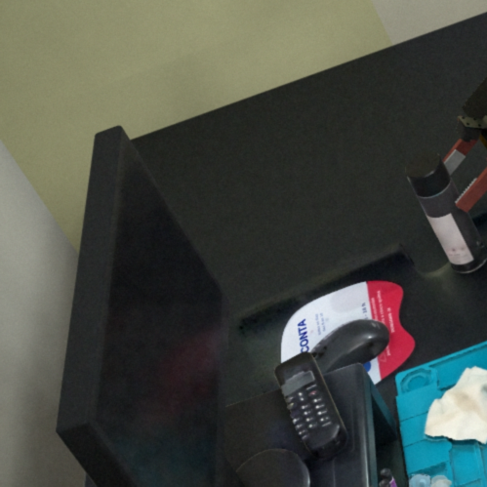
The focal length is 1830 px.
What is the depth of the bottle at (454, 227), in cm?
231.2
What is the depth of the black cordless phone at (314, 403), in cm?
202.9
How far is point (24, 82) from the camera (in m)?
2.807
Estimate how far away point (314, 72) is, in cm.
281.8
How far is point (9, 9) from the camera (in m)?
2.723
